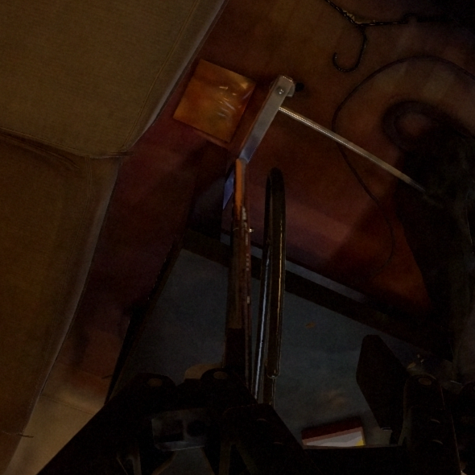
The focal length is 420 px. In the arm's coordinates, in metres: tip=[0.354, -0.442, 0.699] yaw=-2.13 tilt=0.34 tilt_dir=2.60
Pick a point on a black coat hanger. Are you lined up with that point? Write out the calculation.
Black coat hanger: pixel (276, 177)
Going straight down, the gripper lands at: (253, 80)
Offset right in the picture: about -0.010 m, after correcting for the viewing angle (in raw pixels, the point is right of the landing spot)
Offset up in the picture: about 0.044 m, after correcting for the viewing angle (in raw pixels, the point is below the landing spot)
Picture right, in the arm's axes = (cos(yaw), sin(yaw)) = (cos(-2.13), sin(-2.13)) = (-0.531, -0.848)
Picture up, in the arm's axes = (-sin(yaw), cos(yaw)) = (0.848, -0.531)
Move = offset right * picture right + offset up * picture up = -0.010 * (-0.531, -0.848) + 0.044 * (0.848, -0.531) = (0.043, -0.015) m
Target = tip + move = (0.354, -0.442) + (0.043, -0.015) = (0.397, -0.457) m
Distance to move = sqrt(0.043^2 + (-0.015)^2) = 0.046 m
Lined up (within 0.02 m)? 0.046 >= 0.02, so no
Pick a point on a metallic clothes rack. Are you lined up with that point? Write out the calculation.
Metallic clothes rack: pixel (241, 266)
Going straight down, the gripper lands at: (253, 80)
Offset right in the picture: about -0.018 m
Offset up in the picture: about -0.132 m
Picture right, in the arm's axes = (cos(yaw), sin(yaw)) = (cos(-2.13), sin(-2.13)) = (-0.531, -0.848)
Picture up, in the arm's axes = (-sin(yaw), cos(yaw)) = (0.848, -0.531)
Move = offset right * picture right + offset up * picture up = -0.018 * (-0.531, -0.848) + (-0.132) * (0.848, -0.531) = (-0.102, 0.085) m
Target = tip + move = (0.354, -0.442) + (-0.102, 0.085) = (0.252, -0.357) m
Distance to move = sqrt((-0.102)^2 + 0.085^2) = 0.133 m
Lined up (within 0.02 m)? 0.133 >= 0.02, so no
